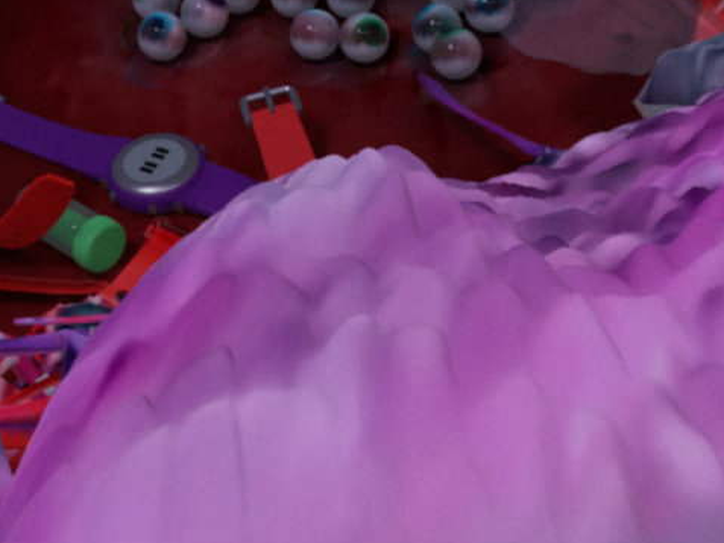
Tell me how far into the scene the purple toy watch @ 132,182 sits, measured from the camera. Approx. 31.2 inches.
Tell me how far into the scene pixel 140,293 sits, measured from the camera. Approx. 20.2 inches.
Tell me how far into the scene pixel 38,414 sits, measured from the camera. Approx. 22.5 inches.
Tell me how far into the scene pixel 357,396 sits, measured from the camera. Approx. 18.2 inches.
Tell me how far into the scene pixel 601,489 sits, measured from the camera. Approx. 17.0 inches.
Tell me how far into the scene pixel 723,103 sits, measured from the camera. Approx. 22.7 inches.
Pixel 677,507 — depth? Approx. 16.9 inches.
